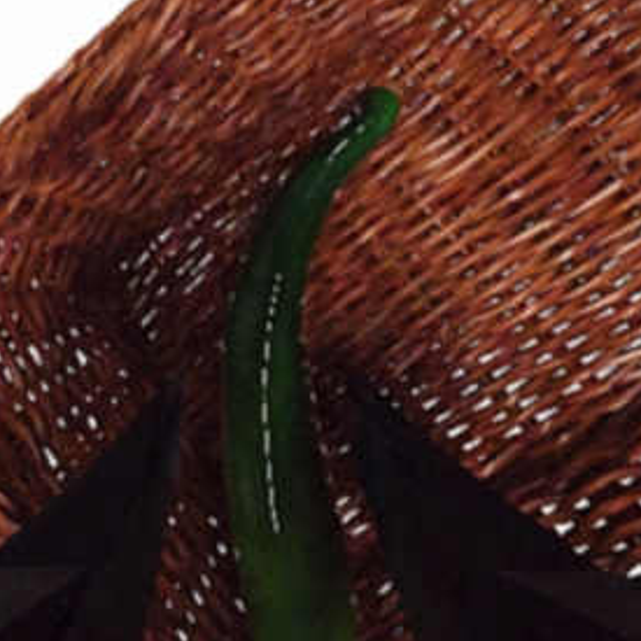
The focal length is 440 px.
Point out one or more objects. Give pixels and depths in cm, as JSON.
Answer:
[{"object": "green vegetable", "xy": [271, 474], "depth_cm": 12.0}]

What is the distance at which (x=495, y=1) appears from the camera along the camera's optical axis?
12.9 cm

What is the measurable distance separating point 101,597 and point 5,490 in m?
0.060

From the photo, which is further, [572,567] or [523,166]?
[523,166]

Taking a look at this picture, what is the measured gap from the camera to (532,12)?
13.0 centimetres

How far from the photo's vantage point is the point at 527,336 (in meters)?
0.143

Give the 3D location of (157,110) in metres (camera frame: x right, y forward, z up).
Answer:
(-0.045, 0.104, 0.057)

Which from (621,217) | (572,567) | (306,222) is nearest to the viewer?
(572,567)

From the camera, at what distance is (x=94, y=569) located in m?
0.065

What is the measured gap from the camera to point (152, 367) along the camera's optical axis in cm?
15.3

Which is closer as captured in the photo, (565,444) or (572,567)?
(572,567)

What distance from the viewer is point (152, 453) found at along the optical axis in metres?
0.089

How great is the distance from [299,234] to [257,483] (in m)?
0.063

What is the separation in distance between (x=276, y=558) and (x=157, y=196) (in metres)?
0.103

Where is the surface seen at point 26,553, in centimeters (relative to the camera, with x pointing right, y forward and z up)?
(-4.3, 6.5, -3.2)

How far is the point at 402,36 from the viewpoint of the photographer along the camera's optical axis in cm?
13.0

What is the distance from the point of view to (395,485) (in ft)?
0.327

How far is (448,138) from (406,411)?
0.274 feet
